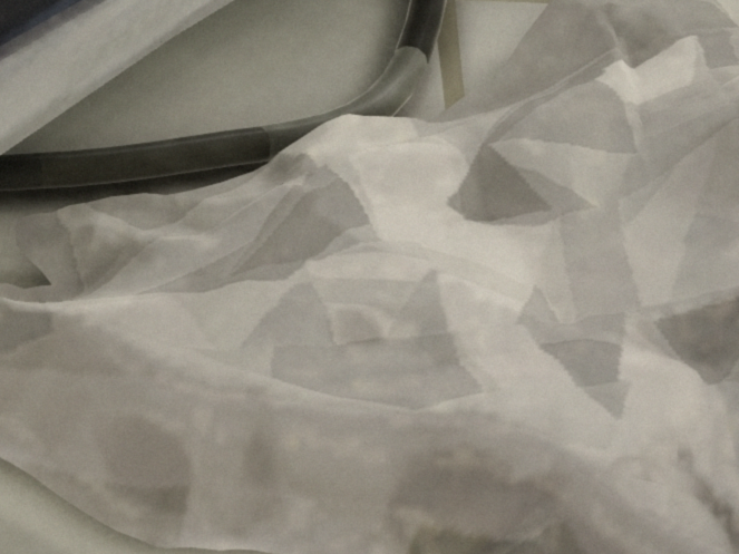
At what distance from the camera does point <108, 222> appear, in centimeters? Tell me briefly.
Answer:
52.1 centimeters.
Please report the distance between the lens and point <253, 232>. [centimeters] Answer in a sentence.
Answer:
That's 51.2 centimeters.
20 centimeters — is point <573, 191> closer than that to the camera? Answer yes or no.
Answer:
no
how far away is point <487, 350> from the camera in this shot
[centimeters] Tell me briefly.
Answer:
Close to 49.2 centimeters.
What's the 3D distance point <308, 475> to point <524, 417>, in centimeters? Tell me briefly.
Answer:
2.9 centimeters
